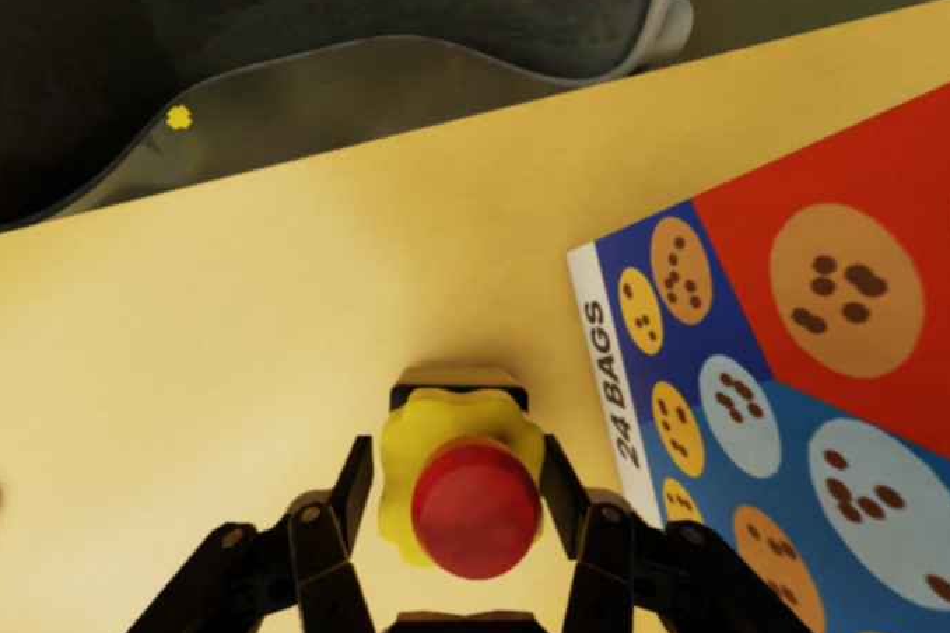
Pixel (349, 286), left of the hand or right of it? left
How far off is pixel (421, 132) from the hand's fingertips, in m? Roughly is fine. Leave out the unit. 0.19
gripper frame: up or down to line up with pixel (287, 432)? down
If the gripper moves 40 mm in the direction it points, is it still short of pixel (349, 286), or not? yes
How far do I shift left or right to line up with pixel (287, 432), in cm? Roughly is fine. 10 to the left
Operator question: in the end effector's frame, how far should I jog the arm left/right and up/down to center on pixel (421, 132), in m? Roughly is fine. 0.02 to the left and 0.15 up
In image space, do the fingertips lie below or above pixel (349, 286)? below
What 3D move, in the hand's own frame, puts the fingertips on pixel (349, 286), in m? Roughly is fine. 0.06 to the left, 0.06 up and 0.08 forward
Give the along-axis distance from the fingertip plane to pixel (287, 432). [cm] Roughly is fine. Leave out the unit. 5
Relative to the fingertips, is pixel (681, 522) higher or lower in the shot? lower
